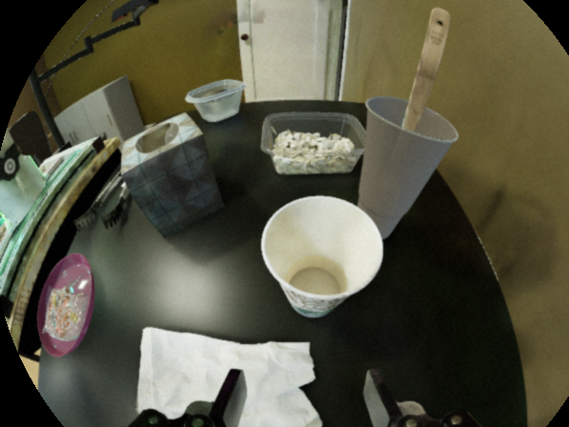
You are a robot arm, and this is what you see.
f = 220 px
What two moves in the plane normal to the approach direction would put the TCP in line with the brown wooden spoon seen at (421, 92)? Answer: Right by 5.0 inches / up by 8.9 inches.
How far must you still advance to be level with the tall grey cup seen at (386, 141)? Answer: 3.0 inches.
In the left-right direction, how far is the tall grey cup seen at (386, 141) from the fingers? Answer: Right by 2.8 inches.
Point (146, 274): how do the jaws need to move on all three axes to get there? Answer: Left by 8.9 inches / up by 0.4 inches / forward by 5.6 inches.
